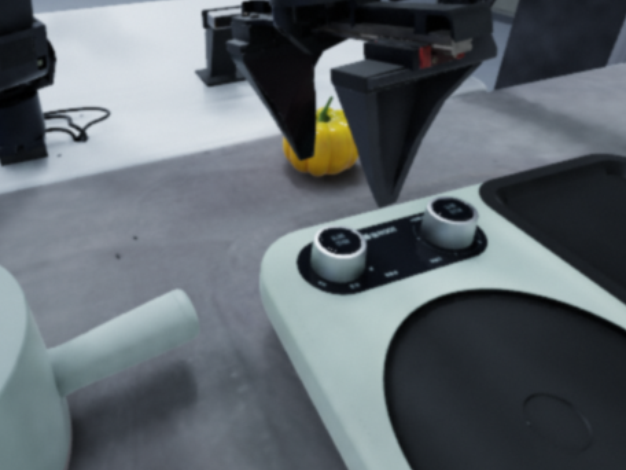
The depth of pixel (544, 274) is 32.1 cm.
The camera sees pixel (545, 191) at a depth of 41.1 cm.
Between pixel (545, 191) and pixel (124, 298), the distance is 34.4 cm.
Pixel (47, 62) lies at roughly 42.6 cm from the camera.
